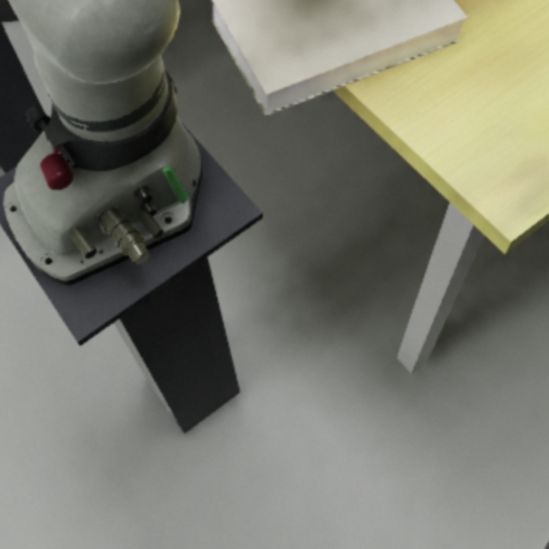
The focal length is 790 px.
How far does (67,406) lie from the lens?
5.003ft

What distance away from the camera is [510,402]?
152.0 cm

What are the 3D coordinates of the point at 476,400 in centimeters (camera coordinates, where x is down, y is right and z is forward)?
(22.1, 35.7, 152.1)

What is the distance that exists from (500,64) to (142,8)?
21.60 inches

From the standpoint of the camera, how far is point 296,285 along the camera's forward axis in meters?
1.615

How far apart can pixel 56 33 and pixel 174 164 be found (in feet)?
0.963

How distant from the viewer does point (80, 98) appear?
64.4cm

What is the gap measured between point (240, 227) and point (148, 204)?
104 mm

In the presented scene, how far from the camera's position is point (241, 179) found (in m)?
1.715

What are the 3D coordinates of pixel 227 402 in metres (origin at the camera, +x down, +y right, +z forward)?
(0.237, -0.093, 1.525)

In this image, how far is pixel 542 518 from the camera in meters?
1.443

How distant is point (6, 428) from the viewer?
1.510 m

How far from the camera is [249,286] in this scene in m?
1.616

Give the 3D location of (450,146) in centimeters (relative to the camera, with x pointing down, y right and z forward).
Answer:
(-14.0, 18.7, 87.5)

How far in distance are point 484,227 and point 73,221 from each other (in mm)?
423

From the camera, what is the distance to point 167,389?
4.081 ft
